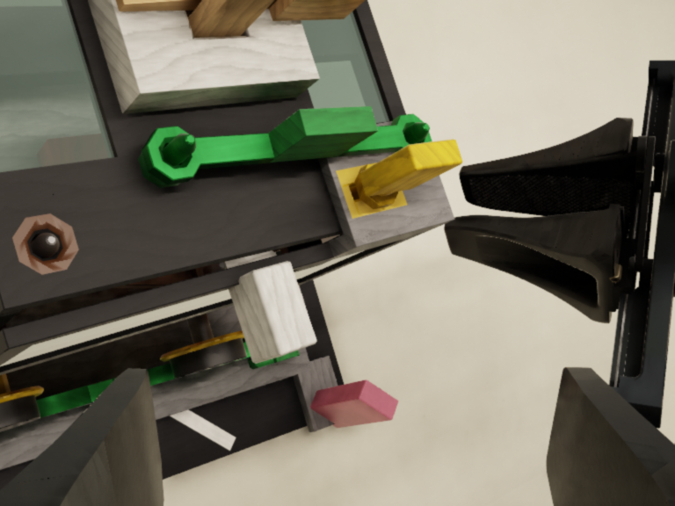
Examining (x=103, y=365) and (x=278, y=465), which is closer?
(x=103, y=365)

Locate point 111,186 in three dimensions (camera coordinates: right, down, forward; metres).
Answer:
(-0.061, -0.018, 0.216)

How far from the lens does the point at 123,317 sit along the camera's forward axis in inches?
8.59

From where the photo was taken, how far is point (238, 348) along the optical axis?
0.38 meters

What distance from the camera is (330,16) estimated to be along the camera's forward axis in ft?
0.83

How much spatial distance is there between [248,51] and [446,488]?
0.35 m

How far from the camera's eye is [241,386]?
1.405 ft

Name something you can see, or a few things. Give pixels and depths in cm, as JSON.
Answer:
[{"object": "carriage", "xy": [202, 359], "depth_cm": 37.0}, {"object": "key", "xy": [381, 185], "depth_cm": 24.0}, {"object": "link", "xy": [350, 129], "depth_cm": 23.0}, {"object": "black framed glass panel", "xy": [252, 287], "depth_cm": 23.2}]

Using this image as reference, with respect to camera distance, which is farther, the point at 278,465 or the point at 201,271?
the point at 278,465

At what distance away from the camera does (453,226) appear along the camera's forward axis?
33.5 centimetres

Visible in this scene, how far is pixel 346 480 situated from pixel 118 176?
29.9cm

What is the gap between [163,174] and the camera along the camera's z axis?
0.21 meters

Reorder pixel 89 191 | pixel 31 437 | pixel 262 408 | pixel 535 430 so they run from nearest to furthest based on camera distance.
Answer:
1. pixel 89 191
2. pixel 31 437
3. pixel 262 408
4. pixel 535 430

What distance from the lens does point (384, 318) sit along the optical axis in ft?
1.68

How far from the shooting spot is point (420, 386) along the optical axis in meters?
0.51

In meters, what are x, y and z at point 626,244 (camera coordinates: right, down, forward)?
(0.113, -0.003, 0.310)

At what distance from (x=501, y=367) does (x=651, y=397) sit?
0.29 m

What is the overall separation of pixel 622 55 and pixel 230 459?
21.37 inches
